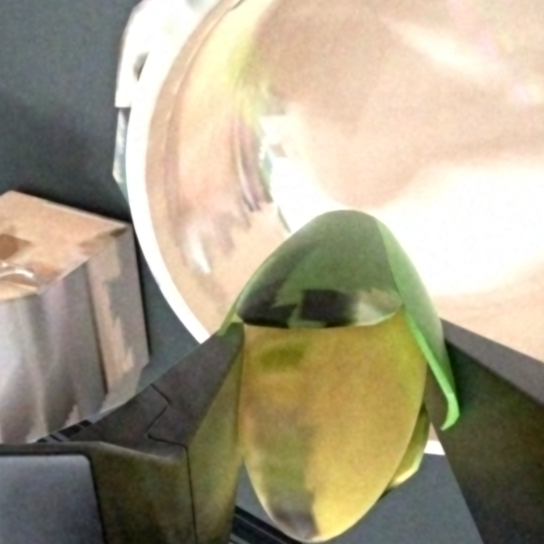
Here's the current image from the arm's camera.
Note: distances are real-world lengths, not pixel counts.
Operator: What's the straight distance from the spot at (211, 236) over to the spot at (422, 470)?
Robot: 7.6 inches
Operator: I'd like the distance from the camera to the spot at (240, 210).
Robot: 6.5 inches
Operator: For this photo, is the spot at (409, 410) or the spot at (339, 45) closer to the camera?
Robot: the spot at (409, 410)
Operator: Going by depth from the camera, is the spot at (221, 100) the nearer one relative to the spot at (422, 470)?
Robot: yes
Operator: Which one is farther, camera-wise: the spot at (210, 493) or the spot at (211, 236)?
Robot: the spot at (211, 236)
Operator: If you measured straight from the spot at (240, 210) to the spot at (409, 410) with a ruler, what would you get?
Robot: 3.7 inches
